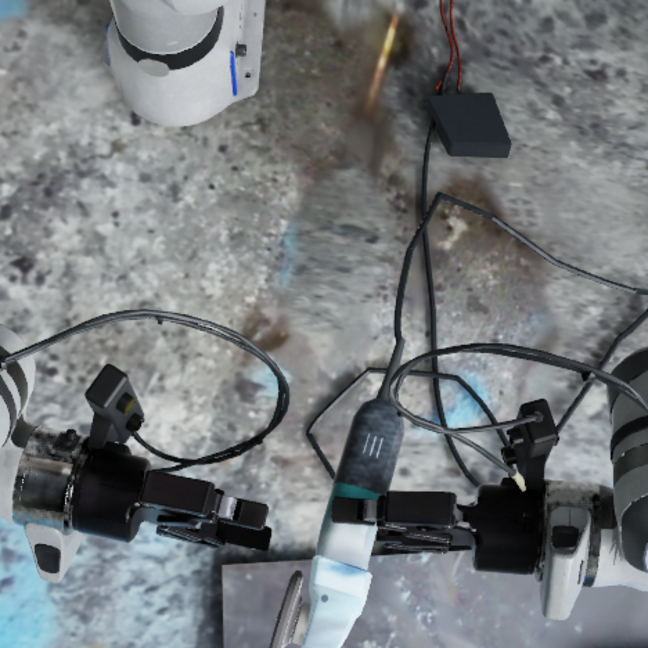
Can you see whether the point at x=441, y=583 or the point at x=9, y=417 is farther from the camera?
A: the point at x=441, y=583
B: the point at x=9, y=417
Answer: A
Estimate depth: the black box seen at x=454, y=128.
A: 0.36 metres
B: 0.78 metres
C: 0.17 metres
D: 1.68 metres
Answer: D
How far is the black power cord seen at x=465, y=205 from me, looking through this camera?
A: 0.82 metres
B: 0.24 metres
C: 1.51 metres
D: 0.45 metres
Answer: C
